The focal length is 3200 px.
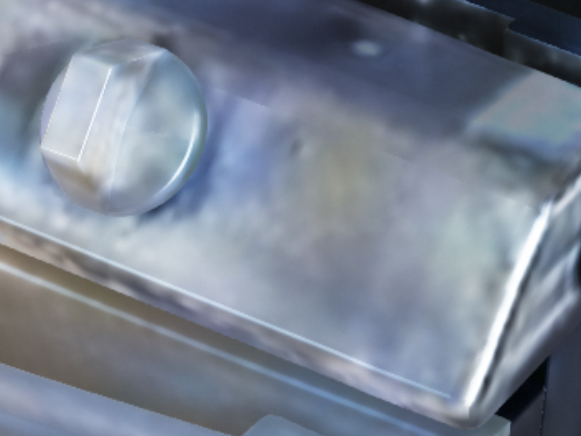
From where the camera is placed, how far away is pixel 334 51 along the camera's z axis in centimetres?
89.9

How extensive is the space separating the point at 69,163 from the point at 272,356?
3.27 inches

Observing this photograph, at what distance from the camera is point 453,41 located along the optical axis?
2.975 ft

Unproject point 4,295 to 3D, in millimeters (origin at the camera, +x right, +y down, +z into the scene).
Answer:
(-84, 23, 941)

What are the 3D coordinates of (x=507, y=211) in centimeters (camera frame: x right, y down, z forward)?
(5.8, -0.2, 86.0)

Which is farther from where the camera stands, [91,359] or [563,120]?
[91,359]

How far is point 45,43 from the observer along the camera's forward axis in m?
0.91

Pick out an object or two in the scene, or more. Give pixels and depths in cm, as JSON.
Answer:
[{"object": "stove knob", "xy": [97, 117], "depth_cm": 87.3}]

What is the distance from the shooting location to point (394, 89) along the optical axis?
0.89 m

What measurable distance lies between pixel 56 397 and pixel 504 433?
12.7 centimetres

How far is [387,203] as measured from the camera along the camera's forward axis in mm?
872

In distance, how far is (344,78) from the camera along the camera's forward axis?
88.9cm

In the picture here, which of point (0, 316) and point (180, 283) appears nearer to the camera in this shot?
point (180, 283)

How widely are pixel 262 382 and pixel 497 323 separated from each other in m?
0.08

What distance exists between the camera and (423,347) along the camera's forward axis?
0.86 meters

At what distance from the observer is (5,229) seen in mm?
911
